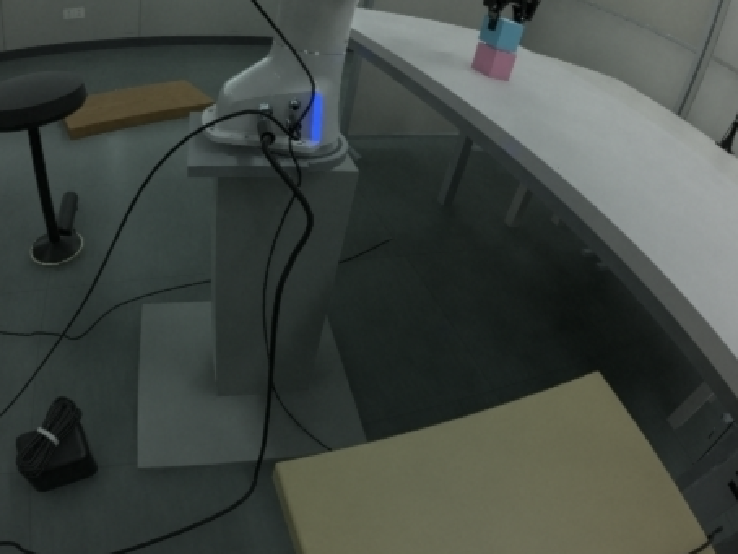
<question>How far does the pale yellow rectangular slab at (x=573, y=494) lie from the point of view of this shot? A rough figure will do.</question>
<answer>around 28cm</answer>
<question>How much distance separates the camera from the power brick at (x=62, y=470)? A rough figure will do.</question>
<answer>around 71cm</answer>
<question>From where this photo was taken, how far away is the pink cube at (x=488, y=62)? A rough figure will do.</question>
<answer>around 85cm</answer>
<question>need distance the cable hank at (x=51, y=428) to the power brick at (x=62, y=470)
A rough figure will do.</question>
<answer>around 9cm</answer>
